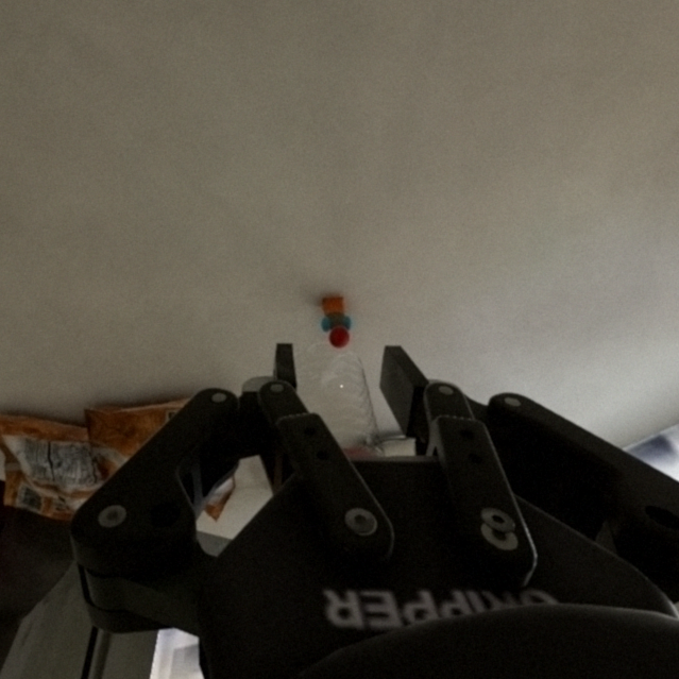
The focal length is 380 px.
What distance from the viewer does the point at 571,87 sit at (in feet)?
0.675

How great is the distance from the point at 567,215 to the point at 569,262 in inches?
1.45

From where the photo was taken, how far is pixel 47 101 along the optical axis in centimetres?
16.3

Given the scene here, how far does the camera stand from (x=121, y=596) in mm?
68

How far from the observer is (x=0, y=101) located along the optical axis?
158mm

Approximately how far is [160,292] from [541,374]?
31.3cm

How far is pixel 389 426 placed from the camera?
38.0cm

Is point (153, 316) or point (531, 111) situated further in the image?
point (153, 316)

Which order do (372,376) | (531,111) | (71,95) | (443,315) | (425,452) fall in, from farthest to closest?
(372,376) → (443,315) → (531,111) → (71,95) → (425,452)

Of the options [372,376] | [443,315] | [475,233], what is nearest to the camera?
[475,233]

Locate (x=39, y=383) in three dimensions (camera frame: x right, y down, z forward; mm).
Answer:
(-256, 37, 282)

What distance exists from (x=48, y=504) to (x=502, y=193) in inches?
18.73

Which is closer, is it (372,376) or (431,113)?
(431,113)

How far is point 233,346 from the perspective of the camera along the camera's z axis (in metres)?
0.286

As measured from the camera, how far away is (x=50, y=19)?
0.474 ft

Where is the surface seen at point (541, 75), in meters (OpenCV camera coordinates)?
(0.093, -0.127, 0.200)

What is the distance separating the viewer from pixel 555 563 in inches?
3.09

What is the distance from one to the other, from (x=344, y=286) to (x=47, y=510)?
1.230 feet

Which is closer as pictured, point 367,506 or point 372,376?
point 367,506

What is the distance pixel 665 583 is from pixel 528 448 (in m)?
0.050

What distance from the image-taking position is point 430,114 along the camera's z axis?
201mm

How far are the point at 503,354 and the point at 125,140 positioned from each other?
0.996 feet

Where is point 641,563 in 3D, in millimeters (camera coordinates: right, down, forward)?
(59, 45, 90)
